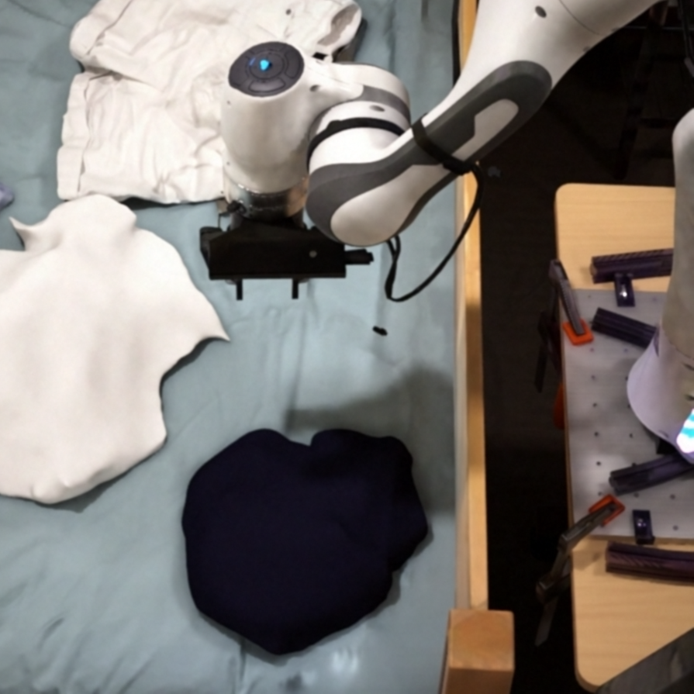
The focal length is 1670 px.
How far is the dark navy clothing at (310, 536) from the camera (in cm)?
186.8
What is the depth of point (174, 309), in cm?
206.8
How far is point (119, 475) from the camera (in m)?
1.95
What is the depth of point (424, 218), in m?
2.16
